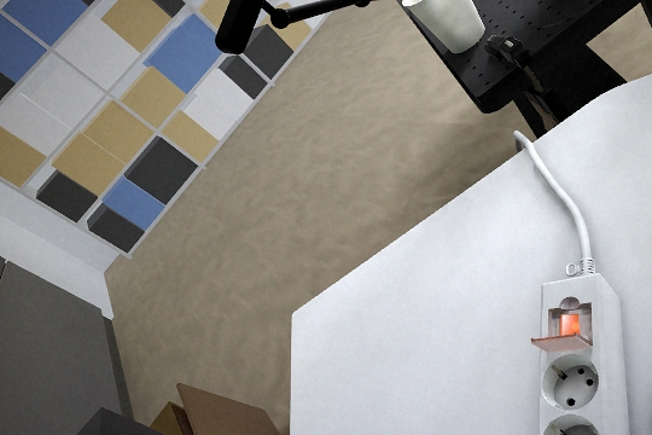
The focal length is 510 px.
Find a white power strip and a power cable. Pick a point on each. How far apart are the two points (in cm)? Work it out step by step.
White power strip: at (568, 373), depth ~ 37.1 cm
Power cable: at (517, 138), depth ~ 59.9 cm
Gap in the image plane ~ 20.7 cm
Depth gap = 59.9 - 37.1 = 22.8 cm
Distance = sqrt(gap in the image plane**2 + depth gap**2) = sqrt(20.7**2 + 22.8**2) = 30.8 cm
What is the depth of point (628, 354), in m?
0.376
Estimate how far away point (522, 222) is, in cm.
52.3
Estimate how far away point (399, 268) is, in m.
0.608
